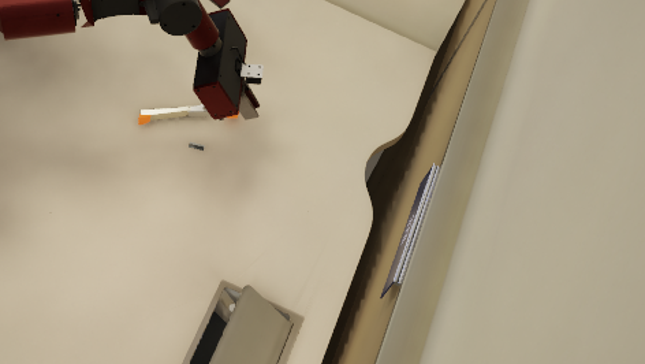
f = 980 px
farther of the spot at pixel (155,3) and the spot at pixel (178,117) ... spot at pixel (178,117)
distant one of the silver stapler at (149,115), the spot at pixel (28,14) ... silver stapler at (149,115)
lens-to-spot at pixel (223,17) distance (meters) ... 1.52
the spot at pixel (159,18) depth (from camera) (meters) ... 1.32
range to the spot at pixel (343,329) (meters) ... 1.69
